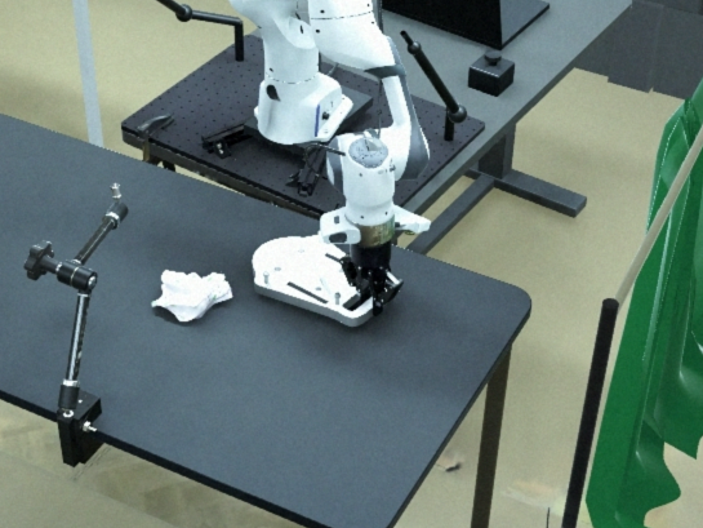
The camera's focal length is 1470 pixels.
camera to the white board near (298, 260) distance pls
2.80 meters.
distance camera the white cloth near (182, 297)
2.70 meters.
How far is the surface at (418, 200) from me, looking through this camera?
3.02 meters.
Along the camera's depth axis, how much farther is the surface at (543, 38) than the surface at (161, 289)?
0.77 meters.
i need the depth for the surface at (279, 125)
3.05 meters.
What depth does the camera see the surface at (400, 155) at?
2.58 meters.
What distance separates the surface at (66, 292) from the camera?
2.75 meters.
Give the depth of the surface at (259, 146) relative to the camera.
3.13 meters.
